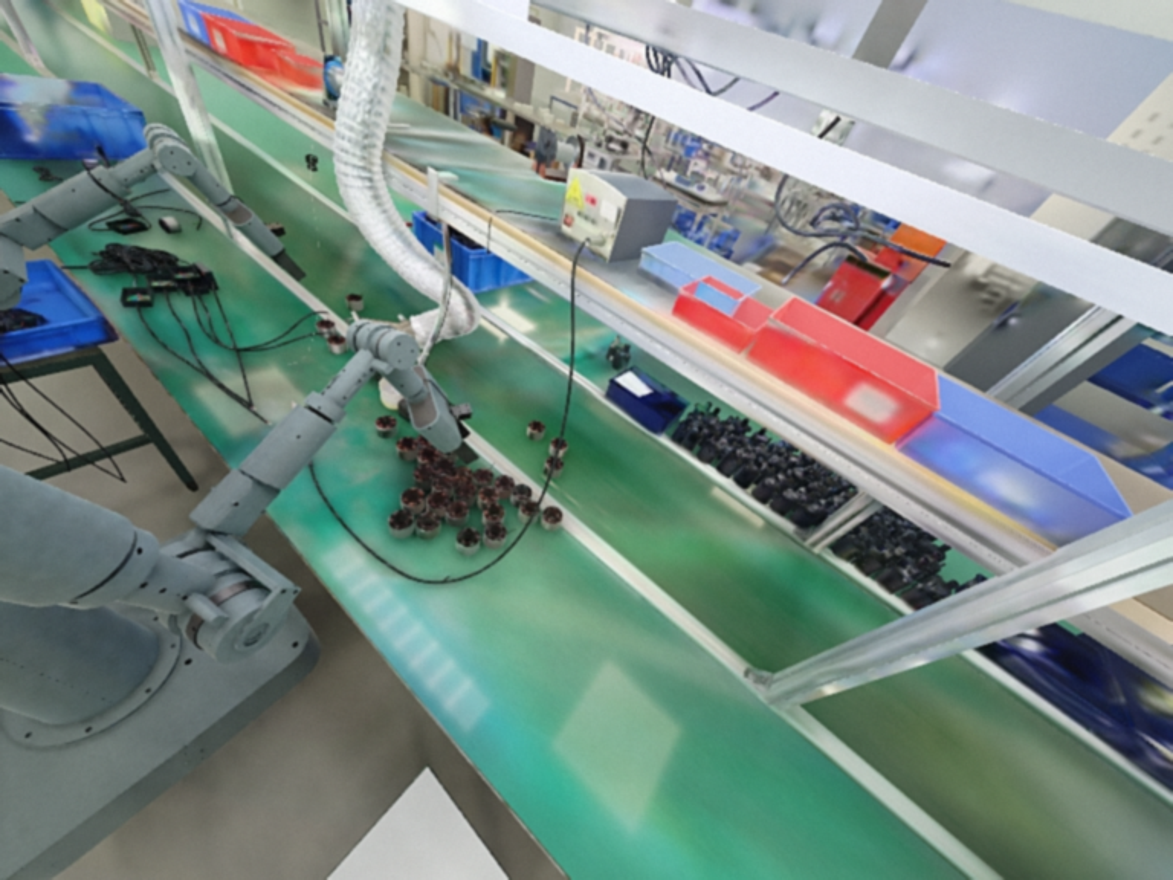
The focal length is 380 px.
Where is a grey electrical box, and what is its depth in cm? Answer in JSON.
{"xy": [604, 213], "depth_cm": 57.1}
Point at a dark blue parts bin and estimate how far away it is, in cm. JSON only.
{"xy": [654, 425], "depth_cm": 115.3}
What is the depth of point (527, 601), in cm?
72.6
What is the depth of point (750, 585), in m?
0.886
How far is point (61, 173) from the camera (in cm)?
127.8
